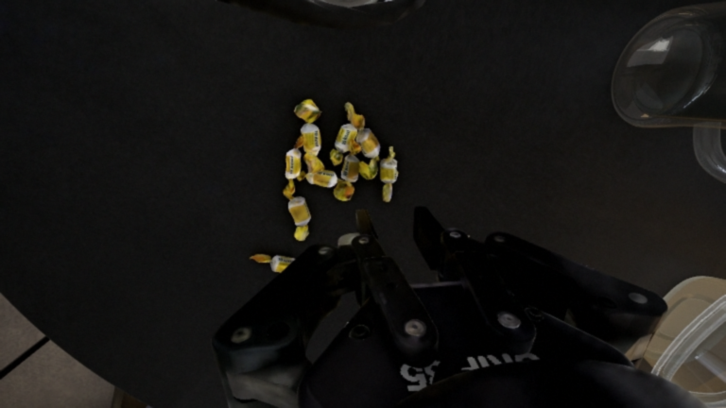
Q1. vertical gripper-frame offset to the spot at pixel (170, 359)? Use centimeters. No need to be exact.
A1. 20 cm down.

Q2. how much further does the gripper need to advance to be level with the wrapped candy at (352, 173)
Use centimeters. No need to be exact.
A2. About 8 cm.

Q3. The gripper needs to line up with the wrapped candy at (352, 173); what side-to-side move does that take? Use centimeters. No need to be exact.
A3. 2 cm left.

Q4. Give the sideways, vertical and forward/back distances from the fingertips to the spot at pixel (678, 152). Use centimeters. No need to be exact.
A4. 31 cm right, 2 cm up, 10 cm forward.

